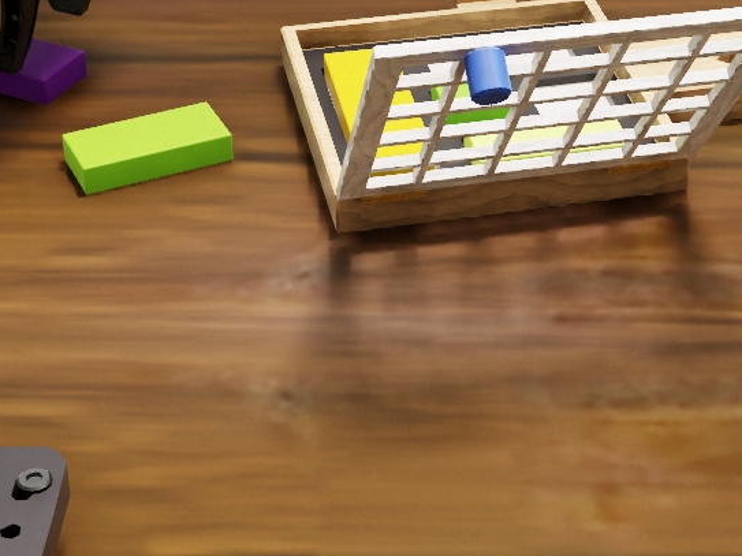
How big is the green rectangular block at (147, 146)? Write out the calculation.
Actual size ≈ 5.8 cm
Edges: (68, 165), (226, 129)
Apparent size = sqrt((226 - 68)^2 + (165 - 129)^2) = 162 px
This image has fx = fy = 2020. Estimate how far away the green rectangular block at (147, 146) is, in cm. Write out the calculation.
Distance = focal length * actual size / apparent size = 2020 * 5.8 / 162 = 72.3 cm
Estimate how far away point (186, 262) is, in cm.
68.6
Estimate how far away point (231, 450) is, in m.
0.602
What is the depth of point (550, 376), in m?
0.634
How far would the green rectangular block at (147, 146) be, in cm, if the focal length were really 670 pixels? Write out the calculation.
Distance = focal length * actual size / apparent size = 670 * 5.8 / 162 = 24.0 cm
